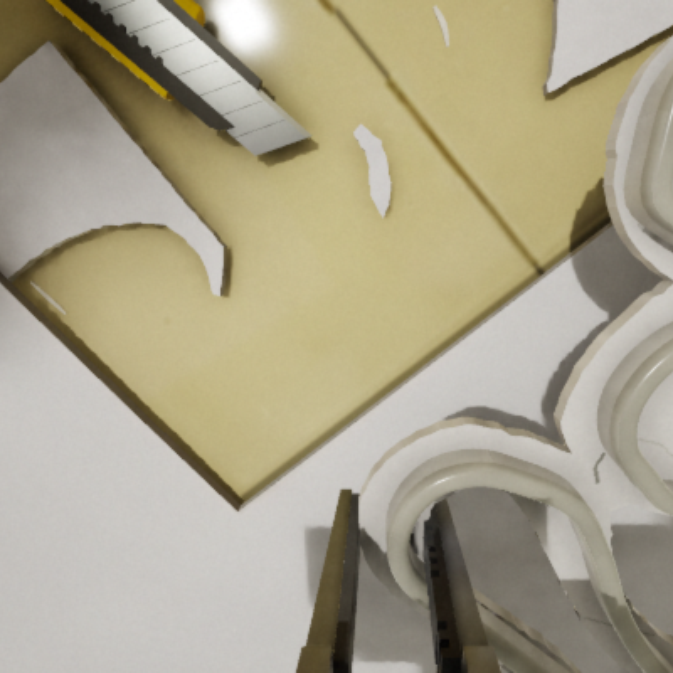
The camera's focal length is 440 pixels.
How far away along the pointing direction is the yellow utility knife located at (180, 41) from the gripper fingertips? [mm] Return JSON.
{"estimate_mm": 45}

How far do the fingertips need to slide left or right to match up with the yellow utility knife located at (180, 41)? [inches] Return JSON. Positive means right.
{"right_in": -2.7}

